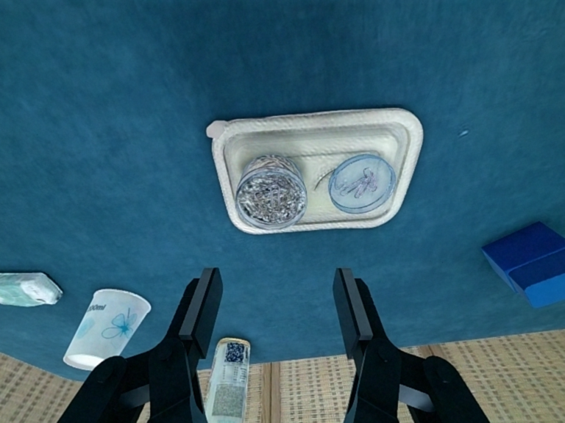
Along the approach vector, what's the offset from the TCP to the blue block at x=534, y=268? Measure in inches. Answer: 3.1 in
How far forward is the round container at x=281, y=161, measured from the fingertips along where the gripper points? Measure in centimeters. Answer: 9.3 cm
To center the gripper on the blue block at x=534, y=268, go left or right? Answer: Right
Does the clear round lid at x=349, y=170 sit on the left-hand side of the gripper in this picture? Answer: No
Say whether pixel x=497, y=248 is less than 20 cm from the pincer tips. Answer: No
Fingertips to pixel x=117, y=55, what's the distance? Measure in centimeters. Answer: 18.9 cm
